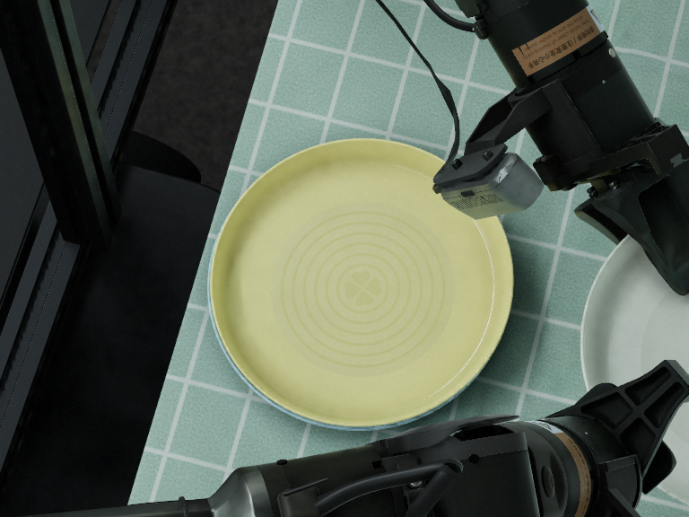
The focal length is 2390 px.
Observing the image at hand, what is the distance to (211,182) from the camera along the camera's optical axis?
2303mm

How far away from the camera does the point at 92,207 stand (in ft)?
4.721

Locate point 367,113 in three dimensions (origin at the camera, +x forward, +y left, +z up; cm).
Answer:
(151.3, -1.4, 9.2)

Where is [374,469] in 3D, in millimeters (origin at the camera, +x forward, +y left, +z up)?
(967, -12, -86)

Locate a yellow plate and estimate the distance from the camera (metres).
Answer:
(367, 230), 1.473 metres

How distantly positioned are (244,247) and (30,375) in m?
0.157

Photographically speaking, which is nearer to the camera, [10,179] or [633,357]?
[633,357]

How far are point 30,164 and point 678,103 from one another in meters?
0.414

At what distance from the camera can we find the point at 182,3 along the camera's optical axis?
236.7cm

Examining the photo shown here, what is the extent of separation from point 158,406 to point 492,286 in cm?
21.6

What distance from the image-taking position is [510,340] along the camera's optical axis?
1.463m

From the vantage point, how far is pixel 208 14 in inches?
93.02

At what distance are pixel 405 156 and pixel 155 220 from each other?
0.638 m

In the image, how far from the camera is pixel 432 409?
142.5 cm

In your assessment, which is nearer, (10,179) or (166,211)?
(10,179)

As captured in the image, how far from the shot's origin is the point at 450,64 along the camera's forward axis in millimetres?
1525

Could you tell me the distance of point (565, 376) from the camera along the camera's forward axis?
4.774 ft
